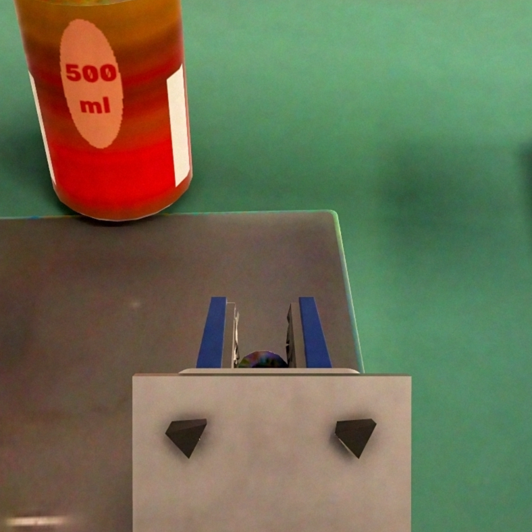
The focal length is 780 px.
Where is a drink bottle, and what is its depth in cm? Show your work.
Location: (111, 118)
Edges: (32, 87), (186, 77)
Apparent size = √((186 - 32)² + (87 - 77)²) = 154 px
Physical size ≈ 7.0 cm
Depth = focal length · physical size / apparent size = 780 · 7.0 / 154 = 35.5 cm
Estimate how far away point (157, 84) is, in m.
0.346
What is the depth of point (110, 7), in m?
0.312
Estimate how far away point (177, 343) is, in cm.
33.7
